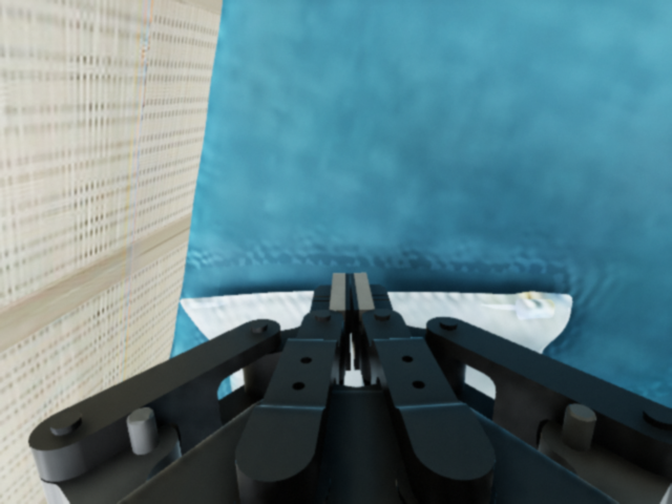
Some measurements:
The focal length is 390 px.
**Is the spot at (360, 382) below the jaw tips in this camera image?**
Yes.

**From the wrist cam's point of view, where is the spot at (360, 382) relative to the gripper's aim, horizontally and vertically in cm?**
1 cm right, then 6 cm down.

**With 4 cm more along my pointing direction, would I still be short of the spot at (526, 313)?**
No.

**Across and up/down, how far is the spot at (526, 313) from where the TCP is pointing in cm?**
8 cm right, then 1 cm down.

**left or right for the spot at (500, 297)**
Right.

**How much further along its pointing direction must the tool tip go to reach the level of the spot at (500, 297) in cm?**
3 cm.

